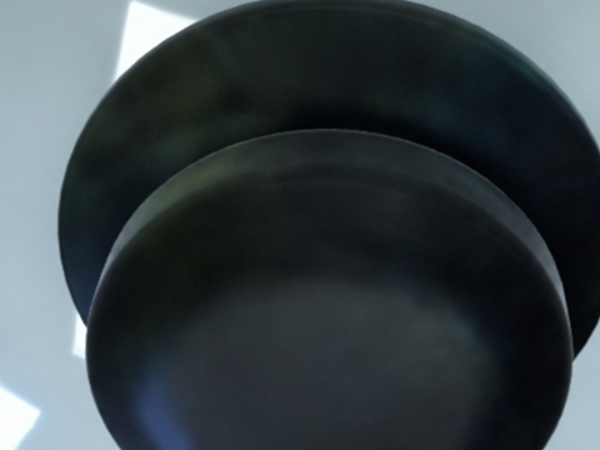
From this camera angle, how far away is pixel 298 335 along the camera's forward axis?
0.359ft

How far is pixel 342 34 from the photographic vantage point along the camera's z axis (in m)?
0.119

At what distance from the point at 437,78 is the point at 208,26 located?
0.073 feet

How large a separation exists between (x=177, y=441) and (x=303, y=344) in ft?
0.056

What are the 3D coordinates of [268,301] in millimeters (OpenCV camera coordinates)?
(-3, 7, 108)

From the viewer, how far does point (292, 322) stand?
0.109 m

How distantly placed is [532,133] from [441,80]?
0.011 meters

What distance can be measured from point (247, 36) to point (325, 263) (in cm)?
2.6

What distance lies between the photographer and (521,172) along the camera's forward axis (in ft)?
0.405

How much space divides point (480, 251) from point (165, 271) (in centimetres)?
2.7

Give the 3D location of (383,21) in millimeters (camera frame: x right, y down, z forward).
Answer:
(8, -19, 118)

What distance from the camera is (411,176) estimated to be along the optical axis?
10.7cm

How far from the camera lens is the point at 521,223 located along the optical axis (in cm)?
11.2

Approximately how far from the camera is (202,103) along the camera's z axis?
0.402 ft

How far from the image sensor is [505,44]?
12.1cm

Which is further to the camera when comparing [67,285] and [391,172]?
[67,285]

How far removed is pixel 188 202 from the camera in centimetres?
10.9

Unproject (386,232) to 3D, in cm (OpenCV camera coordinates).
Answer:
(0.7, 0.1, 10.6)

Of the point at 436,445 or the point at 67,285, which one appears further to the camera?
the point at 67,285
